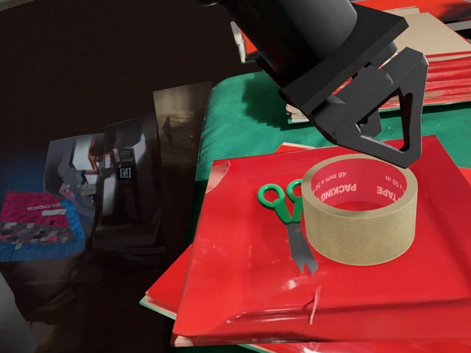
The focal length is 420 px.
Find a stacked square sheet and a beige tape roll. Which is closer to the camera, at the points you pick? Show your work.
Stacked square sheet: at (462, 52), depth ≈ 53.0 cm
Beige tape roll: at (325, 185), depth ≈ 37.6 cm
Compare the depths: 37.6 < 53.0
Closer to the camera: beige tape roll
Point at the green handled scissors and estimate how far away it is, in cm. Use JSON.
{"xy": [300, 250], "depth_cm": 34.0}
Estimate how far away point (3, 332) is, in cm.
74.9
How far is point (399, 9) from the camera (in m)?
0.733
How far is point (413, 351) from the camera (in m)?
0.264
